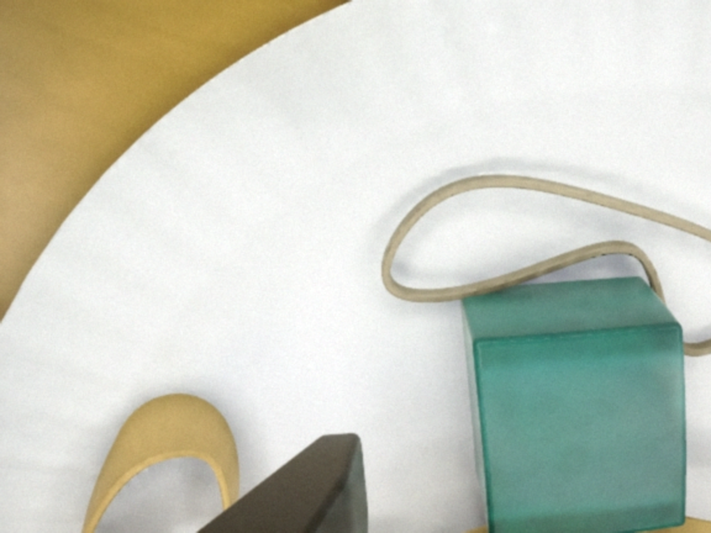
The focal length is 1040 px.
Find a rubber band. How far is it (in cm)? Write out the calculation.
Location: (136, 447)
Edges: (101, 468), (235, 445)
Apparent size = sqrt((235 - 101)**2 + (468 - 445)**2) = 136 px
True size ~ 2.2 cm
Depth = focal length * true size / apparent size = 1040 * 2.2 / 136 = 16.8 cm
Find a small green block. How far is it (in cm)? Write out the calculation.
Location: (584, 411)
Edges: (471, 415), (685, 400)
Apparent size = sqrt((685 - 471)**2 + (415 - 400)**2) = 215 px
True size ~ 3.2 cm
Depth = focal length * true size / apparent size = 1040 * 3.2 / 215 = 15.5 cm
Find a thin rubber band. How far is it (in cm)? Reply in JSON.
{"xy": [702, 348], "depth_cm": 17.7}
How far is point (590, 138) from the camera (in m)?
0.17
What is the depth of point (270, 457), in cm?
18.2
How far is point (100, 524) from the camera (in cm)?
17.3
